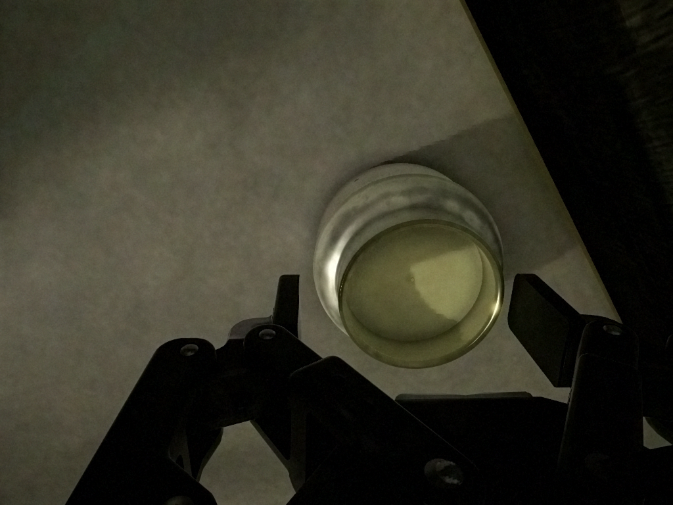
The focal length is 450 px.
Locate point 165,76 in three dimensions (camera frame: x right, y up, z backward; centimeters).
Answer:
(-7.3, 7.5, -19.1)

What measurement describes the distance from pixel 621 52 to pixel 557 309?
19.7 centimetres

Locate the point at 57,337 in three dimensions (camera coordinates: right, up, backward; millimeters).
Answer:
(-146, -45, -235)

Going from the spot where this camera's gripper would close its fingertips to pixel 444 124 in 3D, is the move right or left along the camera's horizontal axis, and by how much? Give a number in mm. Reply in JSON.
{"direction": "right", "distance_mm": 24}

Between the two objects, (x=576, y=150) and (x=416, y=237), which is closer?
(x=416, y=237)

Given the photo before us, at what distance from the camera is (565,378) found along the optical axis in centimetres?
13.0

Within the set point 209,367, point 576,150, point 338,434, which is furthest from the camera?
point 576,150

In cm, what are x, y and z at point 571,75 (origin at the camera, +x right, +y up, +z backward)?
(15.6, 11.7, -29.7)

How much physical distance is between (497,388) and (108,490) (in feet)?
0.749

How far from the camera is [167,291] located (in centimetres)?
22.8

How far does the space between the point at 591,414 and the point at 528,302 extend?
70mm

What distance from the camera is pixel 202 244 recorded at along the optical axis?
21.9cm

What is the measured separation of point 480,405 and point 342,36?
0.157 m

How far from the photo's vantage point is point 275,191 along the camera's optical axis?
0.211 m

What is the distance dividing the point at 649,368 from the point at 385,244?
9.1cm

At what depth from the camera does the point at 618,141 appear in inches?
11.59

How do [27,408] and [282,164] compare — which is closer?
[282,164]

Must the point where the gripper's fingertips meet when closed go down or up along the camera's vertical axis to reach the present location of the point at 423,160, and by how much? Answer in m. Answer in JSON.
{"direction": "up", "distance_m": 0.055}

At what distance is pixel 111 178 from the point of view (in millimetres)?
206

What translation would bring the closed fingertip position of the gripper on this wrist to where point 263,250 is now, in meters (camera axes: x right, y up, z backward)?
(-0.061, 0.014, -0.051)

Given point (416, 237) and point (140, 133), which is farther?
point (140, 133)

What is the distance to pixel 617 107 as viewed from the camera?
27.3 centimetres

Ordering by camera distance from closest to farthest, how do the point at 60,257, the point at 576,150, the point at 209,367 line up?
the point at 209,367 → the point at 60,257 → the point at 576,150

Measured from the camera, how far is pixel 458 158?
0.207 meters

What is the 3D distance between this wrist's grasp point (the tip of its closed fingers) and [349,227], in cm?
3.0

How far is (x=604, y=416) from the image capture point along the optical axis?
8.1cm

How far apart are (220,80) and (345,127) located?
0.187 feet
